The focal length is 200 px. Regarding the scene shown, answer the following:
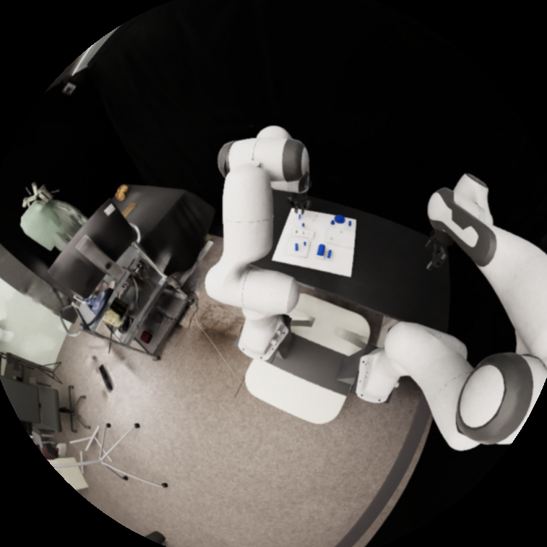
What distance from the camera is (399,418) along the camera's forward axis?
1082mm

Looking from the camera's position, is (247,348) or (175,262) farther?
(175,262)

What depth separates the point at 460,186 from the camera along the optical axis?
1.006 feet

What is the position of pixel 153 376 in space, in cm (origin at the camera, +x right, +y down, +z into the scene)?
(-110.4, 94.3, 145.8)

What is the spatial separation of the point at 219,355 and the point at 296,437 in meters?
0.907

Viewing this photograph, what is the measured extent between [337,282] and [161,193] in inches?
64.78

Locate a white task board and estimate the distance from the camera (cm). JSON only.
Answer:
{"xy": [344, 235], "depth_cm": 98.5}

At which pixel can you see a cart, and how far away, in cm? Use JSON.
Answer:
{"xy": [104, 232], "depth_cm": 84.1}

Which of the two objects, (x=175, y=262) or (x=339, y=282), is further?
(x=175, y=262)

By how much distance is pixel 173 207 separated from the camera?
1416 mm

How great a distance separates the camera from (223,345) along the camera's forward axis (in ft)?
5.169

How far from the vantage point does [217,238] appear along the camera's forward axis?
219.9cm

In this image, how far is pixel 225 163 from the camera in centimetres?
39.7

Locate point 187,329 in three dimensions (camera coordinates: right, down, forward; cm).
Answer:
(-78.0, 50.4, 166.7)

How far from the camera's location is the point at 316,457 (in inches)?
40.55

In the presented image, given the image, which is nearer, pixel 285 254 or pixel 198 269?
pixel 285 254

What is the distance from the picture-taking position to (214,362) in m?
1.507

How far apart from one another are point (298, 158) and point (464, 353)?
607mm

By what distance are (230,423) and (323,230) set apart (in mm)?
1523
